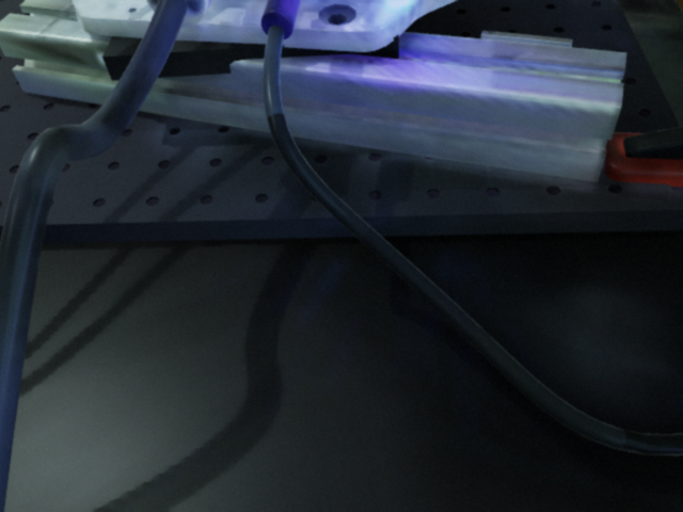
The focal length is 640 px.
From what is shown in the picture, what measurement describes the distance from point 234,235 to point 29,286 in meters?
0.115

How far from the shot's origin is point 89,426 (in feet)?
0.761

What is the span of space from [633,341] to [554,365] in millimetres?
32

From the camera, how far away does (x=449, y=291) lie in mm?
262

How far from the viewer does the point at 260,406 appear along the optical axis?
0.765 ft

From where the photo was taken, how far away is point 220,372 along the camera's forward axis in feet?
0.799

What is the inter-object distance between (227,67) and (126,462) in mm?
176

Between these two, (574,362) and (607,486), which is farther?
(574,362)

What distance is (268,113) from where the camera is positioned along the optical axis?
22.2cm

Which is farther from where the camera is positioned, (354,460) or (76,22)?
(76,22)

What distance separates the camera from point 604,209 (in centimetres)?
26.9

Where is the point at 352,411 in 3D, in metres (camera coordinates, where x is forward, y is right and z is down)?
(0.230, 0.004, 0.056)

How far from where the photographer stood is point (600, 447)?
0.216m

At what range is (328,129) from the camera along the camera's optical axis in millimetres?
302

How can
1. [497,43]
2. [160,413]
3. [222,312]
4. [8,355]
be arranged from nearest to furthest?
1. [8,355]
2. [160,413]
3. [222,312]
4. [497,43]

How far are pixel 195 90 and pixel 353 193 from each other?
0.345ft

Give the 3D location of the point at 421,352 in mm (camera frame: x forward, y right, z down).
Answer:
(244, 30, 37)

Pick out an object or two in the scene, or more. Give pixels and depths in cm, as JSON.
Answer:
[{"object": "black cord", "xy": [501, 356], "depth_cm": 21.1}]
